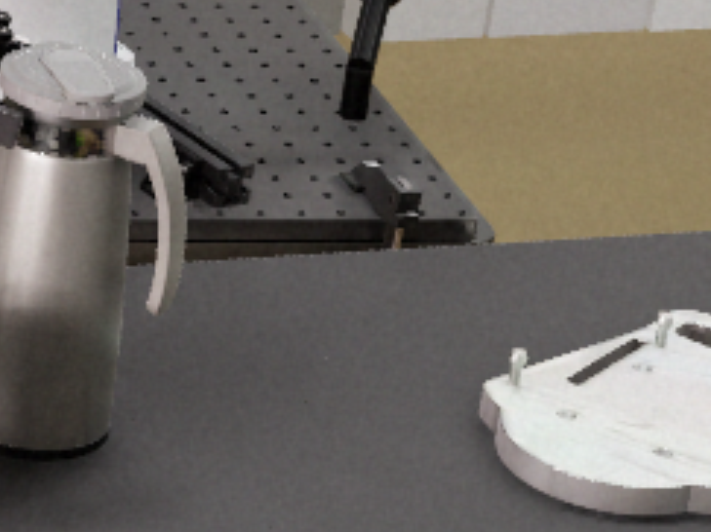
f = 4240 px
Estimate the camera's range to the silver flask seen at (x=74, y=258). Round it.
Roughly 8 ft.
What's the z-distance of point (x=200, y=226) from the camera? Round it.
Roughly 10 ft.
how far apart the silver flask seen at (x=74, y=258) and point (x=367, y=141)
Round it.
Roughly 2 ft.
Please report the distance between the lens and the grey flask lid seen at (x=59, y=80). Round it.
Roughly 8 ft.
Report the depth value at point (x=100, y=399). Round it.
Roughly 8 ft.
So how far away from us is point (x=57, y=209) in this picture? Round it.
Roughly 8 ft.
